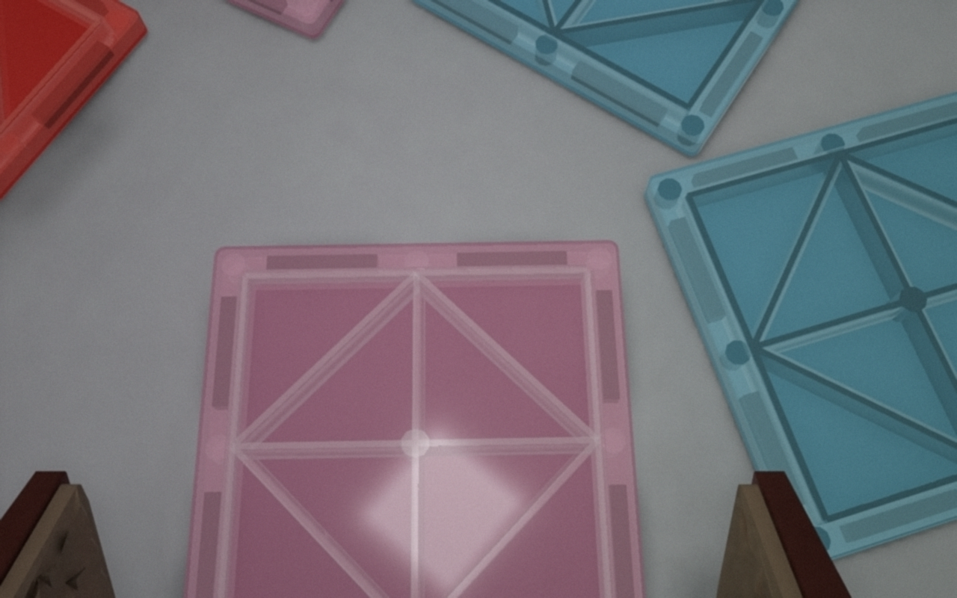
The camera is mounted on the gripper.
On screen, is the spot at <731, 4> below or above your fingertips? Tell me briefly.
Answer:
In the picture, the spot at <731, 4> is above the fingertips.
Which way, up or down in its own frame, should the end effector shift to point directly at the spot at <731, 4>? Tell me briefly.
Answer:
Move the gripper up.
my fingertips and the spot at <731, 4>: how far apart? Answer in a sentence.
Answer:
The distance separating the spot at <731, 4> from the fingertips is 5.2 inches.
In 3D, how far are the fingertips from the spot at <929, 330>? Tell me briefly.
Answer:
The spot at <929, 330> lies roughly 4.1 inches from the fingertips.
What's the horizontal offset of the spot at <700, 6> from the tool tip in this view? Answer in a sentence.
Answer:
The lateral move that lines the hand up with the spot at <700, 6> is 2.1 inches right.
